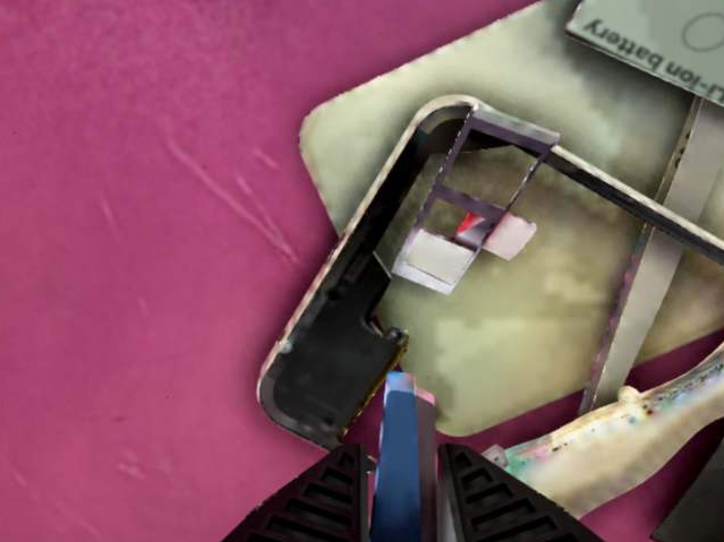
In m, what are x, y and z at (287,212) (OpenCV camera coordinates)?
(-0.015, -0.012, 0.222)

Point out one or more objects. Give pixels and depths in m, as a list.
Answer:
- sim tray [423, 250]: 0.218 m

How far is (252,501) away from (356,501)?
86mm

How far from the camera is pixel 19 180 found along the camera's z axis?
21.8 centimetres

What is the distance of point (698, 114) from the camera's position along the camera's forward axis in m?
0.212

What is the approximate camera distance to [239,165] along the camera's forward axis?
21.9 centimetres

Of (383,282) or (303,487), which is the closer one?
(303,487)

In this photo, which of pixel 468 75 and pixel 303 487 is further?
pixel 468 75

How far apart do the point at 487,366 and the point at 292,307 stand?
1.63 inches

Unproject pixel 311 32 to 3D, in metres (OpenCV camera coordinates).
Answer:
(-0.010, -0.045, 0.212)

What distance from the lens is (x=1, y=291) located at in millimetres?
224

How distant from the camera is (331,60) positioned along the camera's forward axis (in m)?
0.214

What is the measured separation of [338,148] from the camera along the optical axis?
0.712 feet

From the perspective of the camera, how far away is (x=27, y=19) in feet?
0.686

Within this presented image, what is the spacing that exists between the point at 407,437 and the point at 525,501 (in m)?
0.019

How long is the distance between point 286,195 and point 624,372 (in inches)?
2.96

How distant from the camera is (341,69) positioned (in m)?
0.214
